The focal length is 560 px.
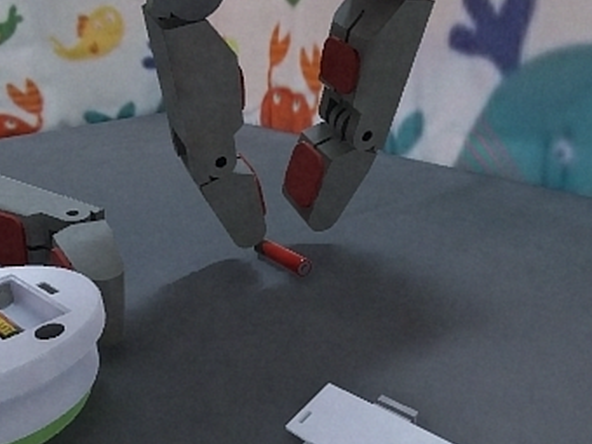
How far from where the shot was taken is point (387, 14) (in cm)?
26.2

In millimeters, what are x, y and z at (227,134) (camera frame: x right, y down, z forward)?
(-32, -39, 253)

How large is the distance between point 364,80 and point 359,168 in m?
0.049

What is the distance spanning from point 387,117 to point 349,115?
0.019 meters

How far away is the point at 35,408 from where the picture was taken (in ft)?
0.525

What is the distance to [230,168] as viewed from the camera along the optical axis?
26.4cm

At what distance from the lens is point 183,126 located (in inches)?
9.57

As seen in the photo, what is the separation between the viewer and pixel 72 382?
0.564 feet

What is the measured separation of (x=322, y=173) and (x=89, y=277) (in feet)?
0.442

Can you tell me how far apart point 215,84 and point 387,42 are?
0.271 ft

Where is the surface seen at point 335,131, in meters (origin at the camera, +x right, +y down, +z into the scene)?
(0.019, -0.047, 0.305)

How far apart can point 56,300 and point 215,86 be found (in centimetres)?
11.0

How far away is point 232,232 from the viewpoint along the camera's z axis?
0.288 meters

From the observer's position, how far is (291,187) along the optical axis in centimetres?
31.9

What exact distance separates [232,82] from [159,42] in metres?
0.034

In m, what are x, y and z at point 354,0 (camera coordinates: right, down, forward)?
(0.026, -0.104, 0.281)

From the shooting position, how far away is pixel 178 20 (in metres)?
0.223

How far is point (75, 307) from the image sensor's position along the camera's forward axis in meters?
0.182
